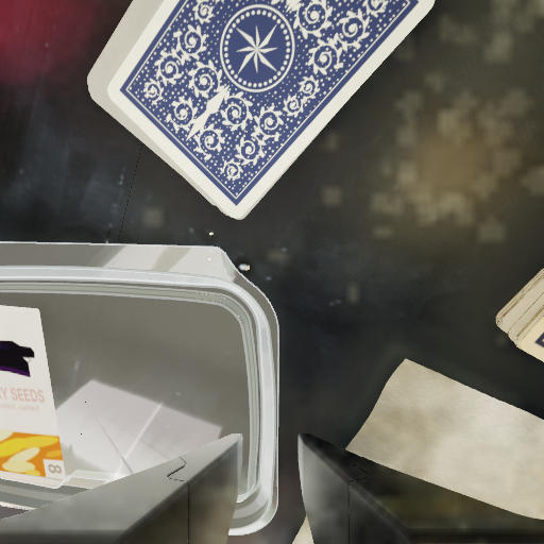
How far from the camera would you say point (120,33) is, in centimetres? 8.8 centimetres.
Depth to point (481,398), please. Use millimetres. 97 millimetres.
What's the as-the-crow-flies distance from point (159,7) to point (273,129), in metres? 0.051 metres.
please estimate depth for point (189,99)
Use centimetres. 8.9 centimetres.
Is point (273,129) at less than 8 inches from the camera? Yes.
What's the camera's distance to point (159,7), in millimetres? 84 millimetres.
